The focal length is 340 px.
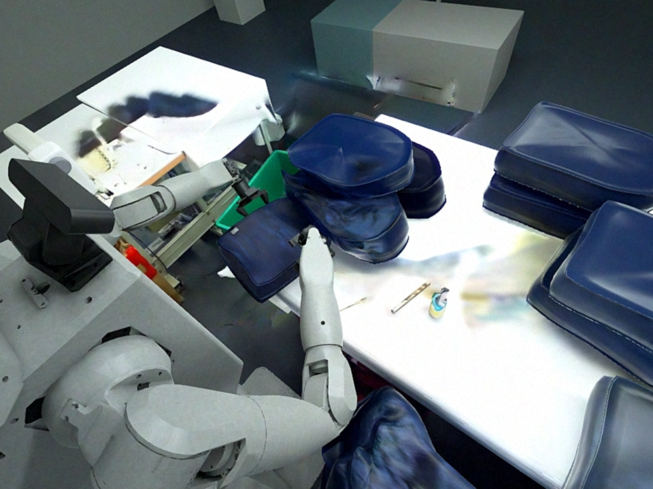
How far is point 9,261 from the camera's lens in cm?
56.4

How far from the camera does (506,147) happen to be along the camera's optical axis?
1141mm

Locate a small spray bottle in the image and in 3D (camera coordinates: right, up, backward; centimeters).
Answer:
[440,298], at (33.5, -15.9, -101.8)

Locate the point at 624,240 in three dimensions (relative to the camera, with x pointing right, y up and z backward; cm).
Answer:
(76.2, 1.2, -88.9)

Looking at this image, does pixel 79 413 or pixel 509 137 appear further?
pixel 509 137

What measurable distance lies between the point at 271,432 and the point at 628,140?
4.281 feet

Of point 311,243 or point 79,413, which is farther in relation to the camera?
point 311,243

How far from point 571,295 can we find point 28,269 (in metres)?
1.112

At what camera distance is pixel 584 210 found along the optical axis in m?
1.126

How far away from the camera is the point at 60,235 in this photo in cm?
39.8

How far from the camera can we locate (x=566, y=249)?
3.490 feet

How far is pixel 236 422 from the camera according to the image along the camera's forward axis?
0.468 meters

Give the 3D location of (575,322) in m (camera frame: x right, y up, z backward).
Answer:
(0.701, -0.221, -0.976)

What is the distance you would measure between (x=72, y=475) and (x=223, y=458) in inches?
9.73

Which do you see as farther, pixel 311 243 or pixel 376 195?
pixel 376 195

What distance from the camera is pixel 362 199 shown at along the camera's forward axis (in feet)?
3.815

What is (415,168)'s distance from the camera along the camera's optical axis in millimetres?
1317

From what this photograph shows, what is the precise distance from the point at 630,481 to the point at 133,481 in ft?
3.038
